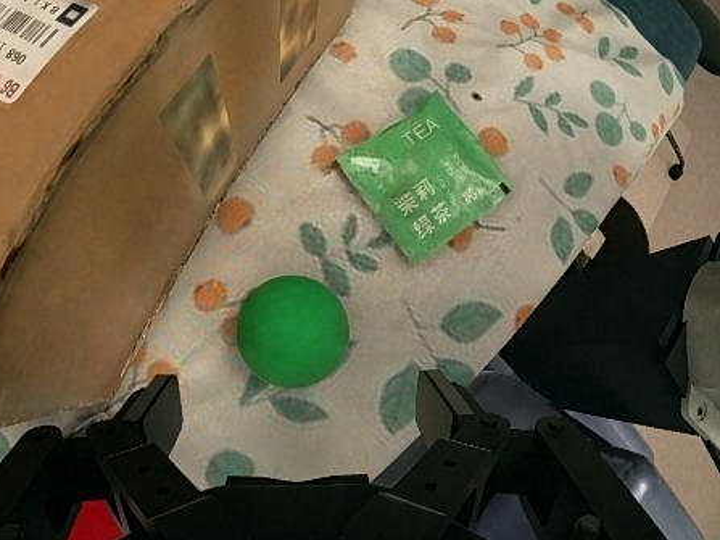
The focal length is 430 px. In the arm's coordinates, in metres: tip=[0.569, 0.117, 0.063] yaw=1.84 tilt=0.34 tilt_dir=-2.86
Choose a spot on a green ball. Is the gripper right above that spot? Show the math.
Green ball: at (313, 339)
Going straight down, the gripper lands at: (299, 378)
Offset right in the picture ≈ 0.008 m
Offset up in the picture ≈ 0.020 m
Picture right, in the arm's axes = (cos(yaw), sin(yaw)) = (cos(1.84), sin(1.84)) = (-0.266, 0.964)
Picture up, in the arm's axes = (-sin(yaw), cos(yaw)) = (-0.964, -0.266)
Move = offset right × picture right + offset up × picture up = 0.008 × (-0.266, 0.964) + 0.020 × (-0.964, -0.266) = (-0.021, 0.002) m
Goal = tip + move = (0.569, 0.117) + (-0.021, 0.002) = (0.548, 0.119) m
Length of the move = √((-0.021)² + 0.002²) = 0.021 m
Lined up (within 0.02 m)? 0.021 ≥ 0.02, so no
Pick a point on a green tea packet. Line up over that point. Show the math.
Green tea packet: at (408, 176)
Going straight down, the gripper lands at: (299, 378)
Offset right in the picture ≈ 0.073 m
Offset up in the picture ≈ 0.125 m
Picture right, in the arm's axes = (cos(yaw), sin(yaw)) = (cos(1.84), sin(1.84)) = (-0.266, 0.964)
Picture up, in the arm's axes = (-sin(yaw), cos(yaw)) = (-0.964, -0.266)
Move = offset right × picture right + offset up × picture up = 0.073 × (-0.266, 0.964) + 0.125 × (-0.964, -0.266) = (-0.140, 0.037) m
Goal = tip + move = (0.569, 0.117) + (-0.140, 0.037) = (0.429, 0.154) m
Length of the move = √((-0.140)² + 0.037²) = 0.145 m
Lined up already (within 0.02 m)? 0.145 ≥ 0.02, so no
